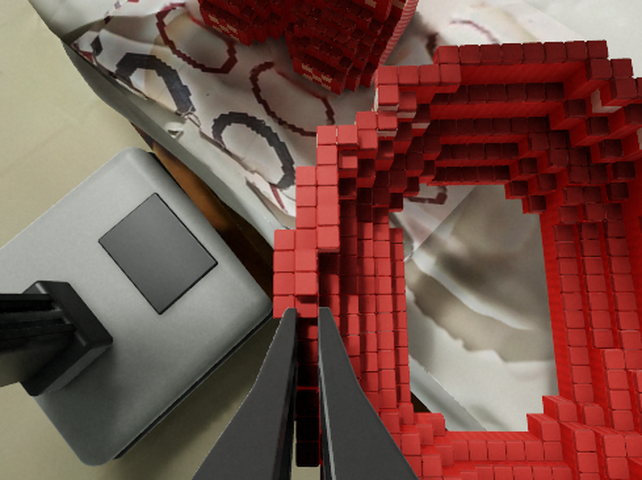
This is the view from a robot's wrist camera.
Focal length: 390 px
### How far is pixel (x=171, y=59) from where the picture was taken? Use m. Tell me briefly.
The z-distance from the camera to pixel (x=171, y=59) is 0.252 m.

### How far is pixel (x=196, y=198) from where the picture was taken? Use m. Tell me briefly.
The z-distance from the camera to pixel (x=196, y=198) is 0.558 m.

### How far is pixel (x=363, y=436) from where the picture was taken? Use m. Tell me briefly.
The z-distance from the camera to pixel (x=363, y=436) is 0.076 m.

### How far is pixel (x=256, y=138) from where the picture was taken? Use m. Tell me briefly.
The z-distance from the camera to pixel (x=256, y=138) is 0.245 m.

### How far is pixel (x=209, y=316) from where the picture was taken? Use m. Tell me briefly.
The z-distance from the camera to pixel (x=209, y=316) is 0.749 m.

